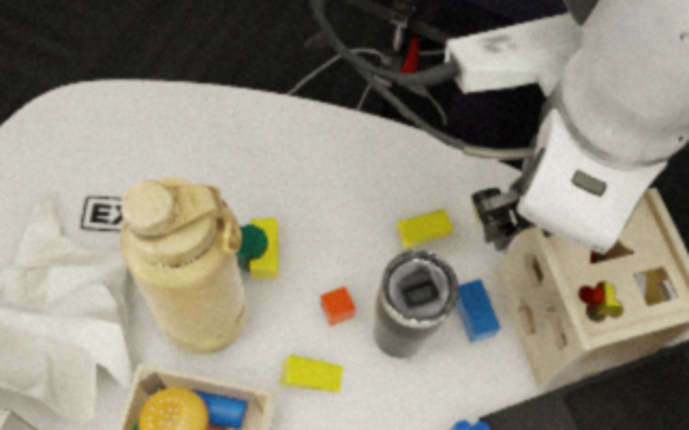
how far away is the white crumpled tissue at [28, 349] from the camera in this shot
Tell me briefly.
Answer: Close to 27.4 in.
I want the one farther from the camera, the spot at [687, 125] or the yellow block at [429, 225]. Tell me briefly.
Answer: The yellow block at [429, 225] sits farther back.
Which one's nearer, the spot at [595, 405] or the spot at [289, 11]? Tell me briefly.
Answer: The spot at [595, 405], I think.
Which is the more distant of the spot at [672, 60] and the red block at [345, 309]? Tell me briefly.
Answer: That would be the red block at [345, 309].
Which of these is closer to the viewer: the spot at [431, 217] or the spot at [649, 236]? Tell me briefly.
Answer: The spot at [649, 236] is nearer the lens.
How far away from the viewer does the spot at [523, 277] sit? Tell me briefly.
Answer: Somewhere near 29.5 in.
